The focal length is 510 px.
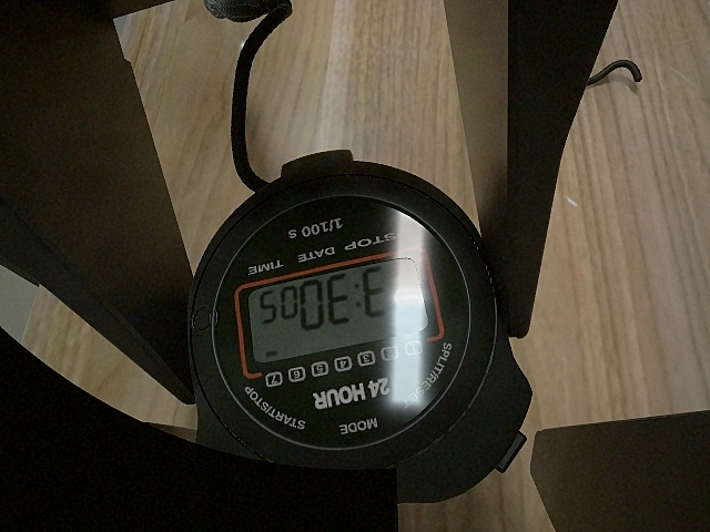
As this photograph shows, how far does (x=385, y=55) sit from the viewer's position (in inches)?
10.23

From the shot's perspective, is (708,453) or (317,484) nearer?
(317,484)

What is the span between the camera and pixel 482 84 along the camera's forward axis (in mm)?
72

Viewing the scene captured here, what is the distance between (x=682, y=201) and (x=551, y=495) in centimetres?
17.9

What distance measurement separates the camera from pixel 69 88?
0.082 metres

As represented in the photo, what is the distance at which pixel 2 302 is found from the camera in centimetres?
112.1

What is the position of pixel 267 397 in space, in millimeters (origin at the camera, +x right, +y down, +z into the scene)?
(-15, 22, 87)

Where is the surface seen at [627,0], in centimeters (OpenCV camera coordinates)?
(14.6, -14.2, 27.4)

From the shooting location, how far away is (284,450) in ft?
0.276

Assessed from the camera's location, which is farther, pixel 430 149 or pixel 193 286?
pixel 430 149

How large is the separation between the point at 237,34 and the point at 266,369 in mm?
228

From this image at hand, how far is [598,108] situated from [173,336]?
0.768 feet

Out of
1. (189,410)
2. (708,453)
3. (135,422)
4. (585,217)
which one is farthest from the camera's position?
(585,217)

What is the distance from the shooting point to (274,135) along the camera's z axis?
24.1 centimetres

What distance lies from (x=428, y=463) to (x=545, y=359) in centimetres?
13.5

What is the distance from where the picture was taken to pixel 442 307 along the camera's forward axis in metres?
0.088

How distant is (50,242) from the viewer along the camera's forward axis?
68 mm
